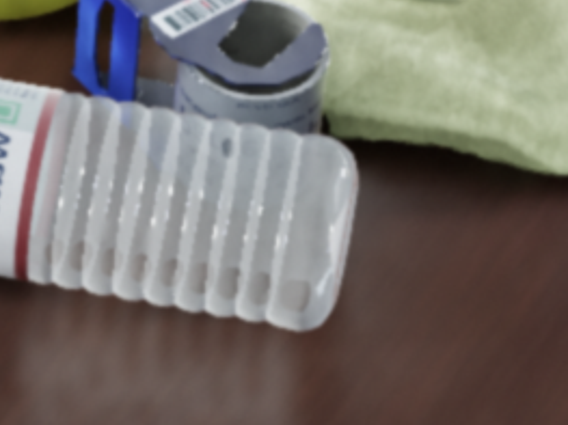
**Question:** Could you check if the blue-grey container located at column 247, row 57 is closer to the camera than 0.7 m?
**Answer:** no

**Question:** The spot at pixel column 152, row 320 and the blue-grey container located at column 247, row 57: distance?
**Answer:** 0.11 m

**Question:** Where along the depth axis is the spot at pixel column 150, row 389, counting from the camera?
**Answer:** 1.42 m

**Question:** Tell me the distance from the camera to the plastic water bottle located at column 96, row 231.
**Answer:** 1.40 m

**Question:** Work out how far the spot at pixel column 68, row 374 is from the camera's viewpoint.
**Answer:** 1.42 m

